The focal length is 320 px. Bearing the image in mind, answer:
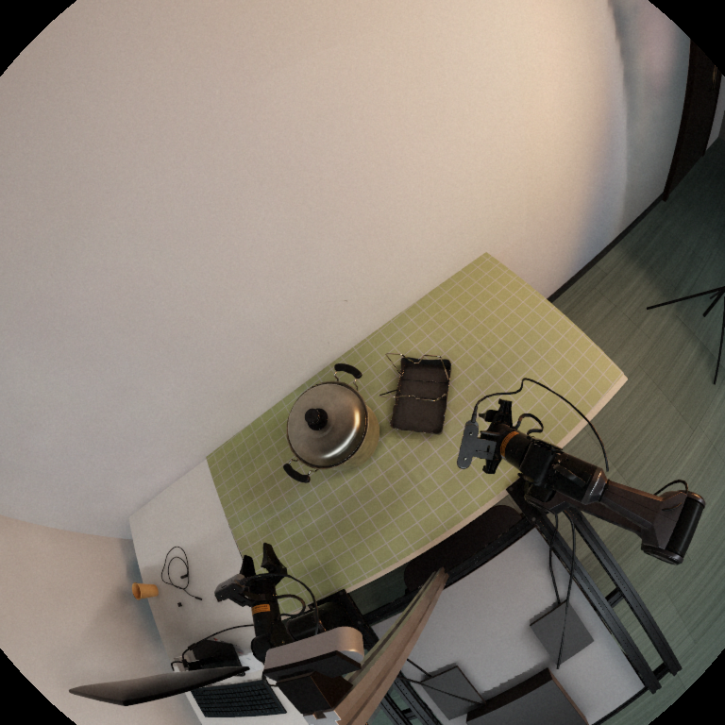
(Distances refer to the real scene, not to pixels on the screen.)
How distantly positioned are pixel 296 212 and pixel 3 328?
26.94 inches

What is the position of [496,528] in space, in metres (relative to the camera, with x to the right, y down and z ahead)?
(0.530, 0.658, 1.068)

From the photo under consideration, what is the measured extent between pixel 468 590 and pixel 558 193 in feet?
4.293

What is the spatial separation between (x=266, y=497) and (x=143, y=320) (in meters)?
0.608

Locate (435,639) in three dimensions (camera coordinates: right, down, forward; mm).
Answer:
(180, 682, 558)

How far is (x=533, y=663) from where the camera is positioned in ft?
1.441

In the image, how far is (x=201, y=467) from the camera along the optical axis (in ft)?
3.301

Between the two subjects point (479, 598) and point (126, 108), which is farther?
point (479, 598)

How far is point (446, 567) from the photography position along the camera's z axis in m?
1.063

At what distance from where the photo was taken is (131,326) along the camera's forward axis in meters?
0.547

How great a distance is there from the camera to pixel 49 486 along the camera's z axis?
66.4 centimetres

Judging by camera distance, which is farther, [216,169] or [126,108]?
[216,169]

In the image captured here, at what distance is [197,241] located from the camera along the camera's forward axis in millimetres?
512

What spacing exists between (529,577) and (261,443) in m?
0.856

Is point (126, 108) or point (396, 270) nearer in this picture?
point (126, 108)

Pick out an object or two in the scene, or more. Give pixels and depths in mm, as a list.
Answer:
- keyboard [257, 705]: 535 mm
- dark grey rack [420, 375]: 865 mm
- silver pot lid [329, 435]: 704 mm

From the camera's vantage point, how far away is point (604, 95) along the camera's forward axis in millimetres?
613

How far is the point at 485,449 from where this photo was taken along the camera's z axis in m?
0.500
